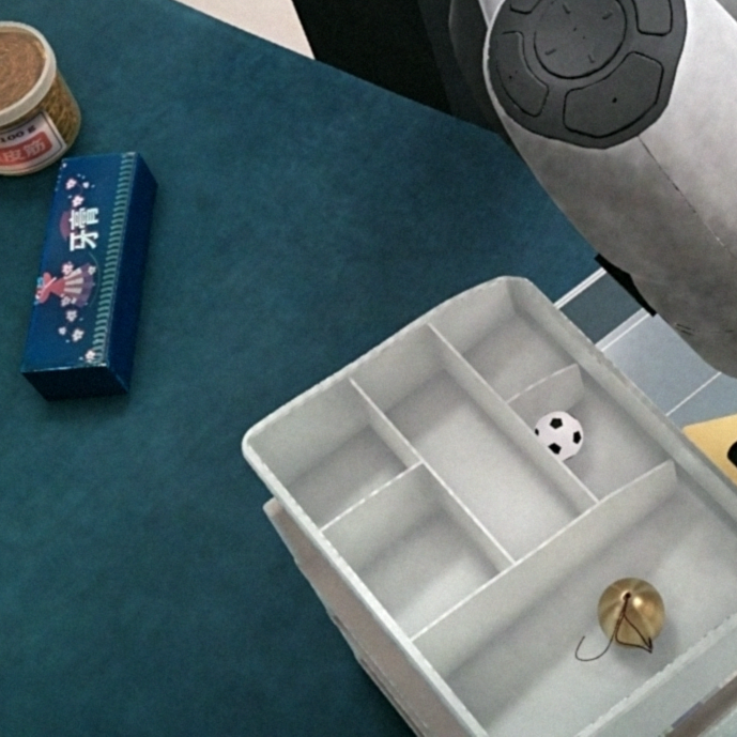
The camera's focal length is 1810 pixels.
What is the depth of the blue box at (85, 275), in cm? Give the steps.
Real size ≈ 6.5 cm
Edges: (39, 269), (144, 284)
Size in pixels = sqrt((144 - 39)^2 + (284 - 269)^2) = 106 px
Depth = focal length * real size / size in pixels = 1810 * 6.5 / 106 = 111.0 cm
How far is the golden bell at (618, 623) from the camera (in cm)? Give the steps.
Real size ≈ 2.7 cm
Edges: (596, 613), (654, 639)
Size in pixels = sqrt((654 - 596)^2 + (639 - 613)^2) = 64 px
Depth = focal length * real size / size in pixels = 1810 * 2.7 / 64 = 76.4 cm
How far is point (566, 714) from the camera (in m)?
0.768
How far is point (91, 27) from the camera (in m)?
1.297
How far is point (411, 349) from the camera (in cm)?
84.2
